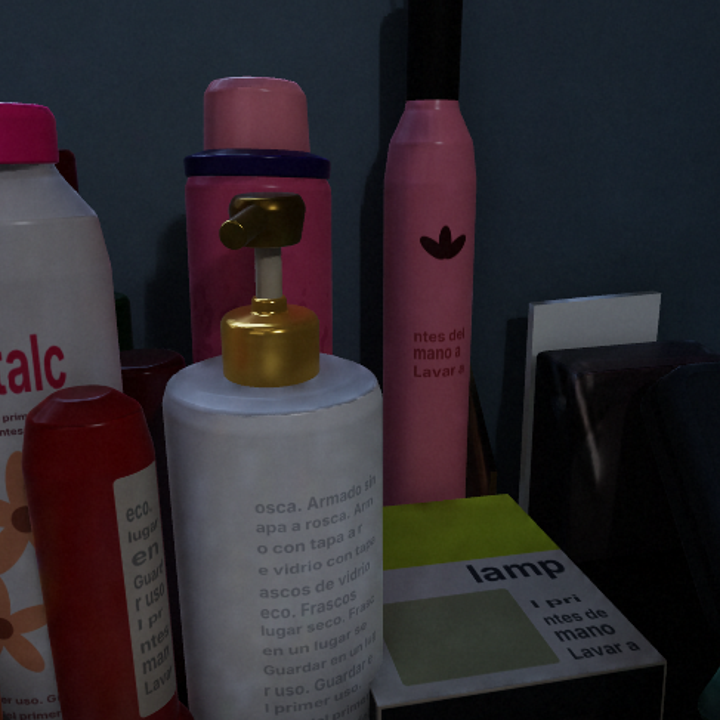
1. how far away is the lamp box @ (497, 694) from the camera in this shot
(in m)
0.287m
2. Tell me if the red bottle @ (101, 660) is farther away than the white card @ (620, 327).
no
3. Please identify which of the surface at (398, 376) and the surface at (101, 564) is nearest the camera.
the surface at (101, 564)
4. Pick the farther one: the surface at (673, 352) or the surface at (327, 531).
the surface at (673, 352)
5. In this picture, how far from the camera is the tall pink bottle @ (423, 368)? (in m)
0.427m
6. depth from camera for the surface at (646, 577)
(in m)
0.440m
